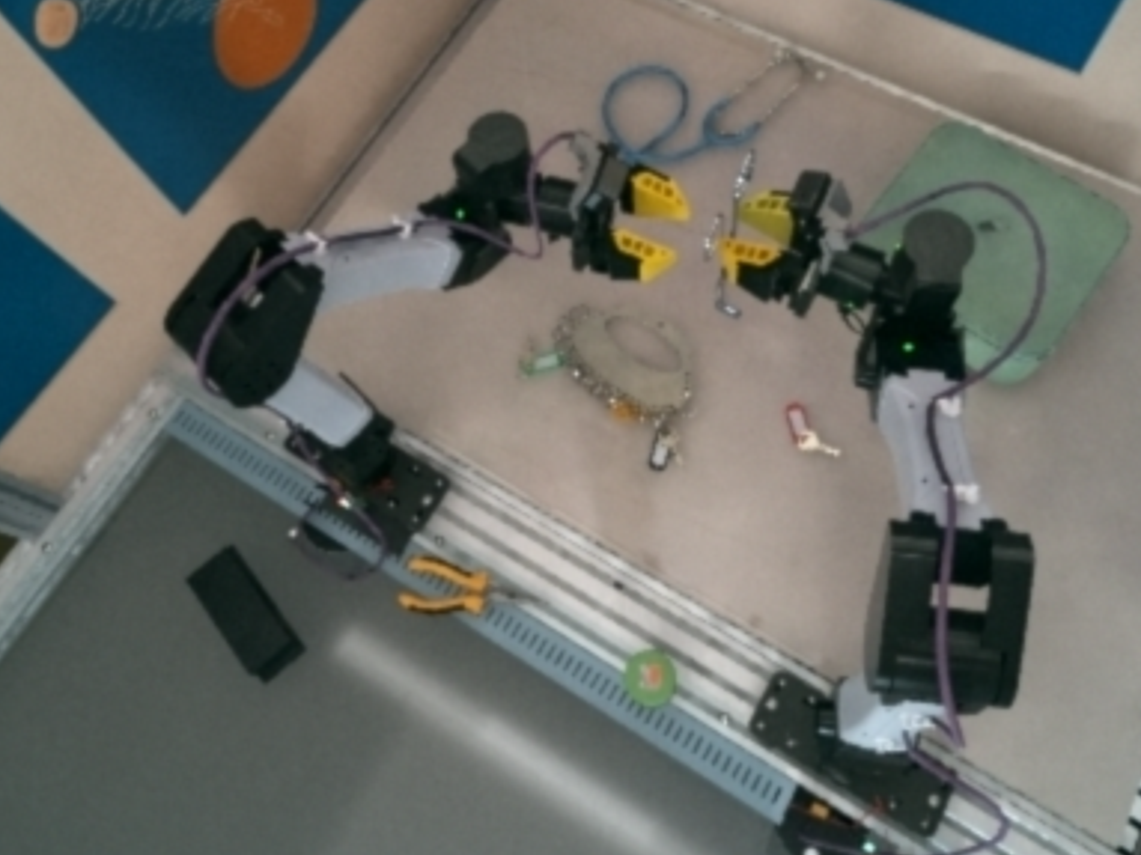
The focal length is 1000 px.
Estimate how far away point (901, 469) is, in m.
0.75
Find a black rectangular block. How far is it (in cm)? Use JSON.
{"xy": [242, 630], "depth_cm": 107.3}
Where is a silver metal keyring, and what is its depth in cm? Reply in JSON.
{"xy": [653, 385], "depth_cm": 117.2}
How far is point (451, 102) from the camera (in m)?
1.37
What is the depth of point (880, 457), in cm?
112.9
